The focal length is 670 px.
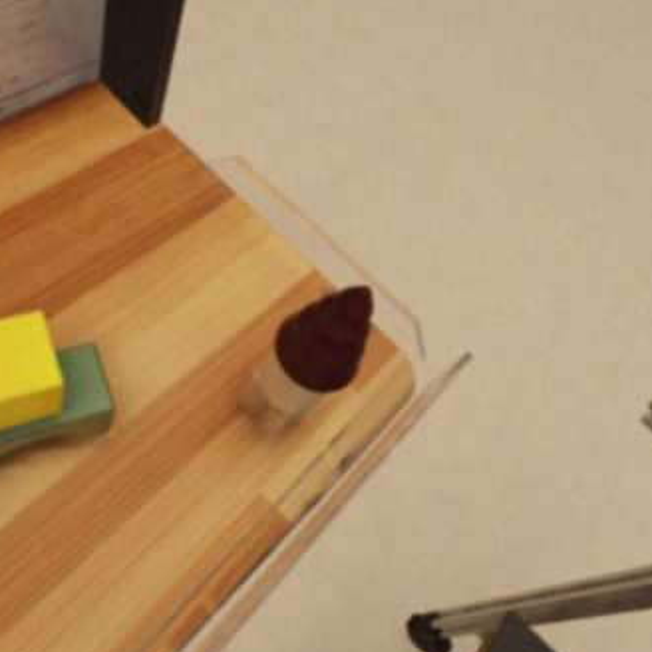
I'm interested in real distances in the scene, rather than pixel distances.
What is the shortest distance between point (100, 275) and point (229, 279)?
0.06 meters

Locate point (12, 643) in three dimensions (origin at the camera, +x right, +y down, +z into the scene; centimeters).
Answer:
(-11.0, 11.0, 23.6)

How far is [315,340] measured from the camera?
0.24 m

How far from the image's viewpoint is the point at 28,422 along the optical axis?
0.786ft

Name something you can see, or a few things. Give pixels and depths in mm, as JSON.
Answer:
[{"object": "dark red tiered cone", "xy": [305, 346], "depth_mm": 238}, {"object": "yellow cube", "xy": [18, 358], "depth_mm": 220}]

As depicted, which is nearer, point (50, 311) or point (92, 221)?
point (50, 311)

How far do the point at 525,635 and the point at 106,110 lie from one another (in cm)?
32.0

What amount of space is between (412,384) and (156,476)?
0.14m

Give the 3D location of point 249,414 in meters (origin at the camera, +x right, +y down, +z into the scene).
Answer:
(-0.036, 0.039, 0.305)

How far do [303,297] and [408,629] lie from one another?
0.60 m

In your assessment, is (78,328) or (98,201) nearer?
(78,328)

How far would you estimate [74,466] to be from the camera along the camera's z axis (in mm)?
268

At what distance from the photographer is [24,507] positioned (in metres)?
0.26

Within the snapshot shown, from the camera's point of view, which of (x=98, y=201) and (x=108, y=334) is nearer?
(x=108, y=334)

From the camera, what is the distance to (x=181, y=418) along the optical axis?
29.3 centimetres

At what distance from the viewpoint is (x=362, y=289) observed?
22.0cm

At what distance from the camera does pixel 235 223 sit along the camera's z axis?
350 millimetres

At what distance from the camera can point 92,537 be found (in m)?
0.26
